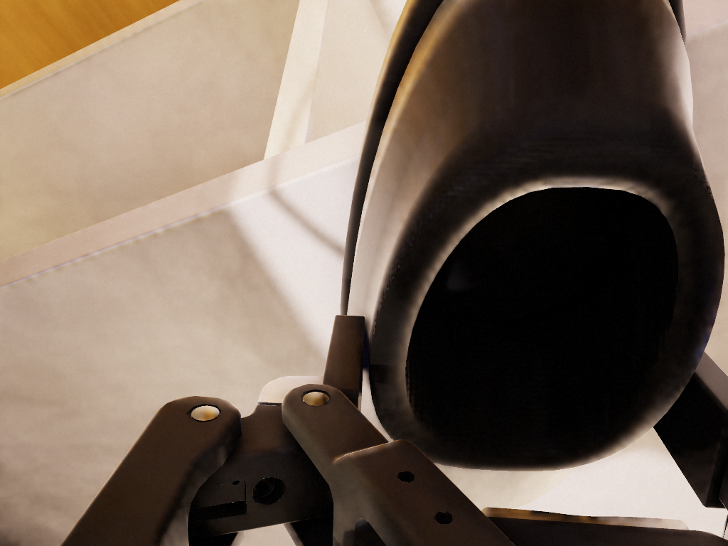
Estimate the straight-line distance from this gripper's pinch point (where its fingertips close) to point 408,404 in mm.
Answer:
36

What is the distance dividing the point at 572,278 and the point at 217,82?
0.305 metres

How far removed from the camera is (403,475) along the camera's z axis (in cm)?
9.5

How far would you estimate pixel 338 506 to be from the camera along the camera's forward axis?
3.99 inches

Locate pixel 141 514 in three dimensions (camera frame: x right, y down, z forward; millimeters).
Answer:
(-30, 32, 91)

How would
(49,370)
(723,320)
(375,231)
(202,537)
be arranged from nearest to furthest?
1. (202,537)
2. (375,231)
3. (723,320)
4. (49,370)

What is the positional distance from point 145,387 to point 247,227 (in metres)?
0.106

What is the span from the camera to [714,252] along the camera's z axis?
0.357ft

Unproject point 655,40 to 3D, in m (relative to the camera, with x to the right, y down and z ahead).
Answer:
(0.047, -0.037, 0.110)

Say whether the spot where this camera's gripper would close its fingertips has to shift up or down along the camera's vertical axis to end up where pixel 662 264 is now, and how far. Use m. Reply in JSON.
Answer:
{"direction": "up", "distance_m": 0.020}

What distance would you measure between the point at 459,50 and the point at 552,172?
33mm

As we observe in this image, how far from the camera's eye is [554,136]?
3.82 inches

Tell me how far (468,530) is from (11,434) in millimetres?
297

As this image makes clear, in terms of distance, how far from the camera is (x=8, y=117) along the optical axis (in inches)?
17.55

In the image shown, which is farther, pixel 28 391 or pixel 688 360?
pixel 28 391

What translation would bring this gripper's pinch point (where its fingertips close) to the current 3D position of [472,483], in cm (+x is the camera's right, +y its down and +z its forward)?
(-0.1, 4.5, 3.7)

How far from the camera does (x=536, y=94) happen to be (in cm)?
10.2

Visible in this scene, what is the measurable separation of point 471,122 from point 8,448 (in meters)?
0.309

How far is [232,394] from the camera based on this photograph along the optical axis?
11.26 inches

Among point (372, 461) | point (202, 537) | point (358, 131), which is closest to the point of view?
point (372, 461)

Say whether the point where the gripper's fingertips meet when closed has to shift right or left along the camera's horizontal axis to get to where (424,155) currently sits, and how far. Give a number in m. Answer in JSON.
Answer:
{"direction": "left", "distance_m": 0.023}

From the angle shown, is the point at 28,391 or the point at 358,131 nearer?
the point at 358,131

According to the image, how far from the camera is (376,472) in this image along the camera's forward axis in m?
0.094

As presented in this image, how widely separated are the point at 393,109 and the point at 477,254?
0.046 metres

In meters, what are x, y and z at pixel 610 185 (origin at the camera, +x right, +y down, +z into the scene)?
(0.036, -0.013, 0.100)

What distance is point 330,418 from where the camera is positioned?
0.114m

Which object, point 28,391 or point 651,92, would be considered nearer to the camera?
point 651,92
